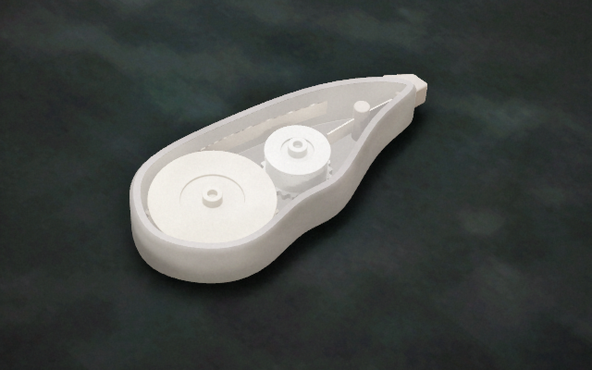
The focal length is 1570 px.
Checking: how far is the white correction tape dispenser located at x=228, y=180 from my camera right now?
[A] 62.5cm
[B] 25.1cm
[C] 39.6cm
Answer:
[C]
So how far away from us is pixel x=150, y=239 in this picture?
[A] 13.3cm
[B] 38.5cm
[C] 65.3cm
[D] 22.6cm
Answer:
[B]
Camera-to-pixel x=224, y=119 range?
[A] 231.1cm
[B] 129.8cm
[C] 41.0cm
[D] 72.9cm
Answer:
[C]
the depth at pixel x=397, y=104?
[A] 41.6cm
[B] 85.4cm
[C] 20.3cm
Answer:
[A]
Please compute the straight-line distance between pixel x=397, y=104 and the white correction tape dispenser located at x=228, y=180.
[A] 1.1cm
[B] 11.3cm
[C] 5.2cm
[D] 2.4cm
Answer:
[C]
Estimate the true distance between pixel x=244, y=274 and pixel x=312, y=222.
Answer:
2.4cm
